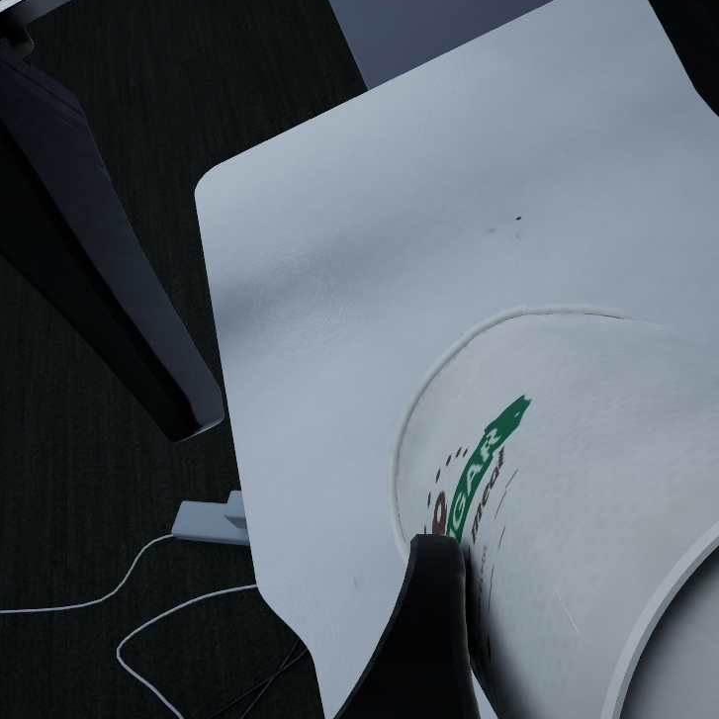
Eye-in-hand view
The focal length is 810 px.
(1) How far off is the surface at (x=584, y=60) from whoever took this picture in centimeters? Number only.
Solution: 60.7
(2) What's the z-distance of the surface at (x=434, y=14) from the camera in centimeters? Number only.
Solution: 90.7
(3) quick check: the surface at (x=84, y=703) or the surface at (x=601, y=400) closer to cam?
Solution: surface at (x=601, y=400)
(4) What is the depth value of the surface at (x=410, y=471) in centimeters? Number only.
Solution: 16.1
